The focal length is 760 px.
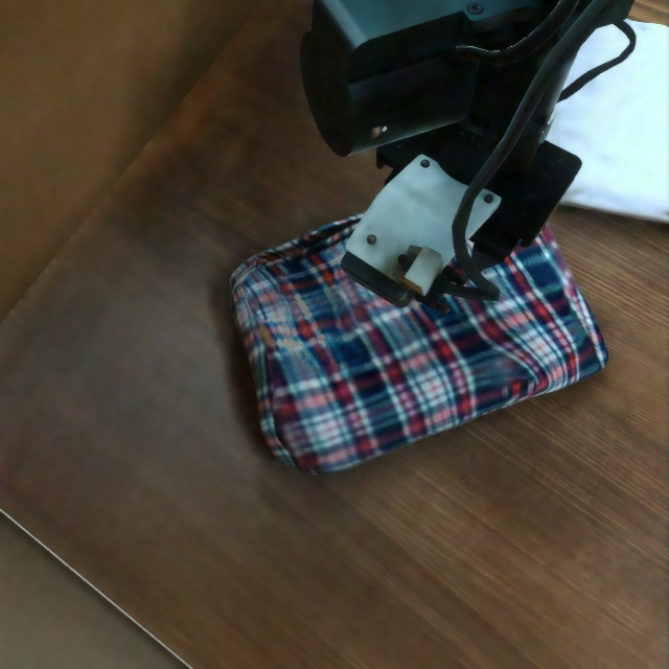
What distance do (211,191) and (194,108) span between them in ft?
0.308

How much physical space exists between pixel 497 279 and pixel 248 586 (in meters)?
0.267

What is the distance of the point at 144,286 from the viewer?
1.986 feet

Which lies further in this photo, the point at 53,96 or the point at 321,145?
the point at 321,145

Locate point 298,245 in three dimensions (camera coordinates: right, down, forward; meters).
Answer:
(-0.027, -0.067, 0.565)

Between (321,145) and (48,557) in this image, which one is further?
(321,145)

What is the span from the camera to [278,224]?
614 mm

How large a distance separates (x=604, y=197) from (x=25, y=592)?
462 millimetres

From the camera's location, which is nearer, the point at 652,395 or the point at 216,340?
the point at 652,395

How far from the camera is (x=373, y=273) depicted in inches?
16.10

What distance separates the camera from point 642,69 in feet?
1.915

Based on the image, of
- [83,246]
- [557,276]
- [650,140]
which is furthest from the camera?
[83,246]

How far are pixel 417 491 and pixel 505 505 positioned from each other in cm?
5.8

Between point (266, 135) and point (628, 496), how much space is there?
15.98 inches

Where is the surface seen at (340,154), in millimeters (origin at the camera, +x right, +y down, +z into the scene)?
(3, -82, 345)

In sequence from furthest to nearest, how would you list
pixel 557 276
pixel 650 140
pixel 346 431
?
pixel 650 140
pixel 557 276
pixel 346 431

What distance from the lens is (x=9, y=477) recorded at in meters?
0.552

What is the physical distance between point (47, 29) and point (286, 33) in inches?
9.44

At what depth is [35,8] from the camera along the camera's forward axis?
0.514m

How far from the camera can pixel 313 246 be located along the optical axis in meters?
0.561

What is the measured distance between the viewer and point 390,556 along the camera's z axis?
0.497 meters

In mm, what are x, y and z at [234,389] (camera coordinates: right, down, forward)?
(-74, 40, 559)

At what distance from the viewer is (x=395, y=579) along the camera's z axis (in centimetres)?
49.1
